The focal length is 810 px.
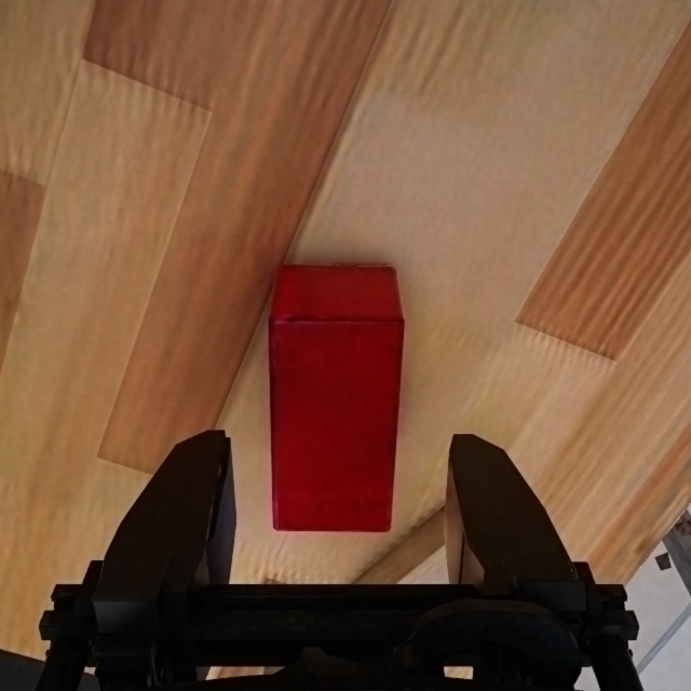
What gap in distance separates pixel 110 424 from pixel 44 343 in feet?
0.10

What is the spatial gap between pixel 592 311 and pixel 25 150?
0.14 m

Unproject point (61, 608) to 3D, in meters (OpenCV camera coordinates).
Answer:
(-0.049, 0.045, 0.139)

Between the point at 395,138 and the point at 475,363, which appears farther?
the point at 475,363

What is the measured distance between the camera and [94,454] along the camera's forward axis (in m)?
0.23

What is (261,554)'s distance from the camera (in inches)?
9.68

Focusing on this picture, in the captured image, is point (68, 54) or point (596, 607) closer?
point (596, 607)

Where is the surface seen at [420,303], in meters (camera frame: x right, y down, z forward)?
(0.019, -0.011, 0.206)

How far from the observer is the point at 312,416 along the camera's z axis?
0.18m

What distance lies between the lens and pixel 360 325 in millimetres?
174

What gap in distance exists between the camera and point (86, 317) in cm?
20.7

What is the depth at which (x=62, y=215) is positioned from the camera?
194 millimetres

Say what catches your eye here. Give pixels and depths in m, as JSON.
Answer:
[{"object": "red block", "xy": [352, 316], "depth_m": 0.174}]

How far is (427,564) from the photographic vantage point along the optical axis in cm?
22.8

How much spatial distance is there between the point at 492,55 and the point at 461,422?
3.81 inches

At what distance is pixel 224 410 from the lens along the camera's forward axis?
221mm

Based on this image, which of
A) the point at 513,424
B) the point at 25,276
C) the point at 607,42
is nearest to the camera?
the point at 607,42

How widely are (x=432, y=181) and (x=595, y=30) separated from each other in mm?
47
